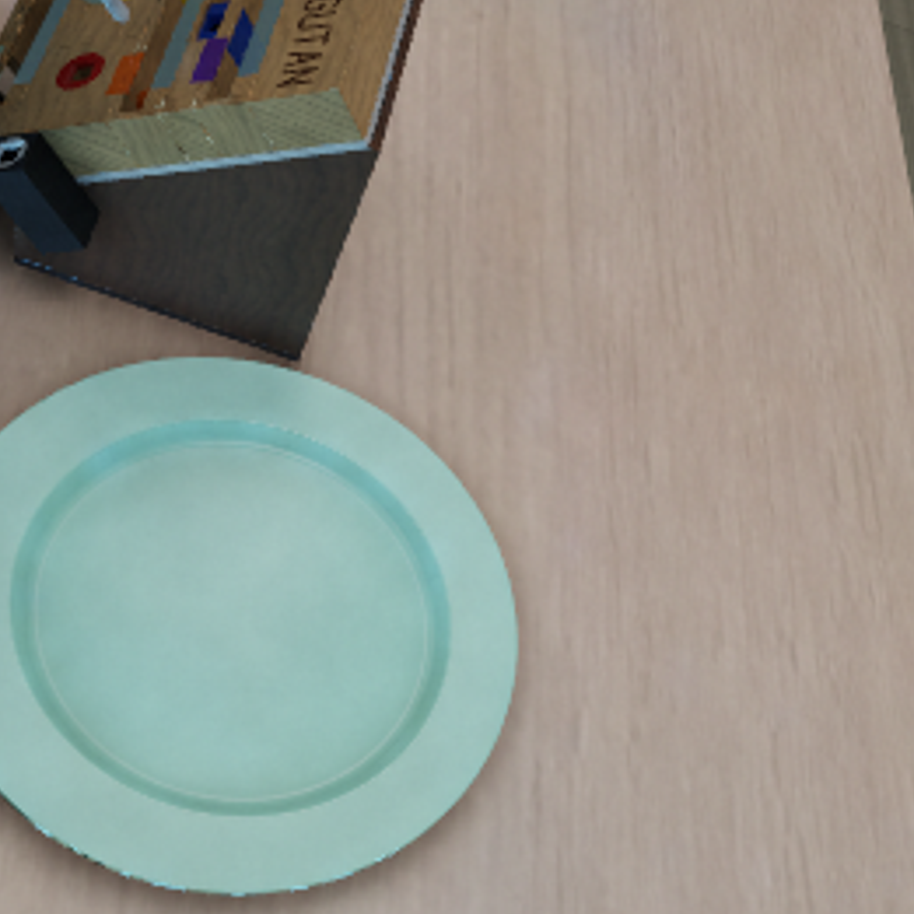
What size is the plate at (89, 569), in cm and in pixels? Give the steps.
Actual size: about 24.5 cm
Opposite edges: (14, 420), (423, 829)
Apparent size = sqrt((423 - 14)^2 + (829 - 420)^2) = 578 px
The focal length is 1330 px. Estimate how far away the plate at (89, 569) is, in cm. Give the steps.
Distance from the camera = focal length * actual size / apparent size = 1330 * 24.5 / 578 = 56.4 cm
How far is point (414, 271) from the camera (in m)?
0.704
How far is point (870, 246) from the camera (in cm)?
86.2
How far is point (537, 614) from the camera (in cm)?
64.7
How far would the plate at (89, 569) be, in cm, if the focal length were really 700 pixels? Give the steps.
Distance from the camera = focal length * actual size / apparent size = 700 * 24.5 / 578 = 29.7 cm
